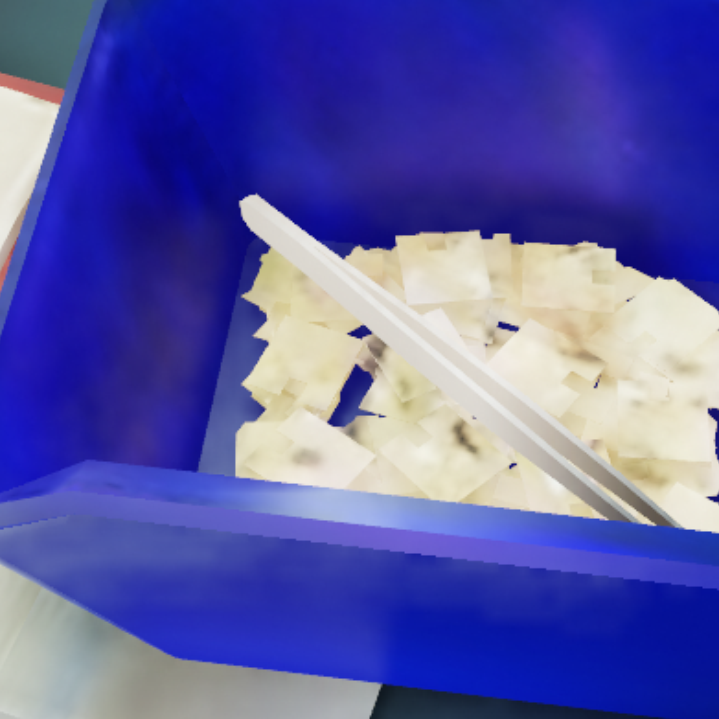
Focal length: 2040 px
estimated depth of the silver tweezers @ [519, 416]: 31.9 cm
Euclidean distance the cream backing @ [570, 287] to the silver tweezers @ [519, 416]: 3.6 cm
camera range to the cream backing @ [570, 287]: 34.6 cm
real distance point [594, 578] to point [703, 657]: 2.9 cm
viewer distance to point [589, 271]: 34.8 cm
